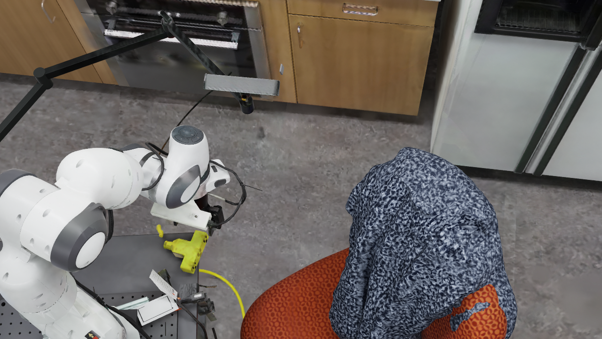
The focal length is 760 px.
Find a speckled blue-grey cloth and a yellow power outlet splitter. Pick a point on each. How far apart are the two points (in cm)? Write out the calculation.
Speckled blue-grey cloth: at (403, 275), depth: about 173.7 cm
Yellow power outlet splitter: at (192, 256), depth: about 191.2 cm
Offset across the image: about 50.9 cm
Depth offset = 191.2 - 173.7 = 17.5 cm
Straight-line distance = sqrt(offset across the image^2 + depth offset^2) = sqrt(50.9^2 + 17.5^2) = 53.8 cm
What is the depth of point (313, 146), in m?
2.905
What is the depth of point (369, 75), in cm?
258.3
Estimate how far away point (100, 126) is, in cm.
298.8
